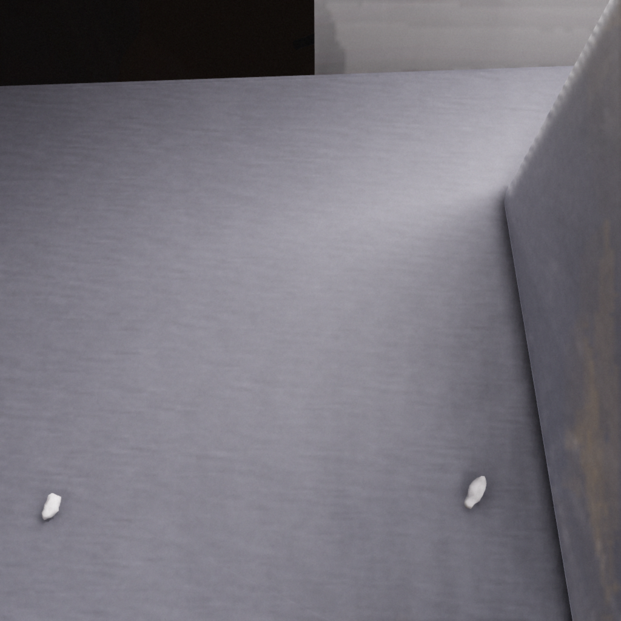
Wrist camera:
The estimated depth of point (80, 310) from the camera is 18 cm.
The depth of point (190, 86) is 21 cm.
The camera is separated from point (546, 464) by 17 cm.
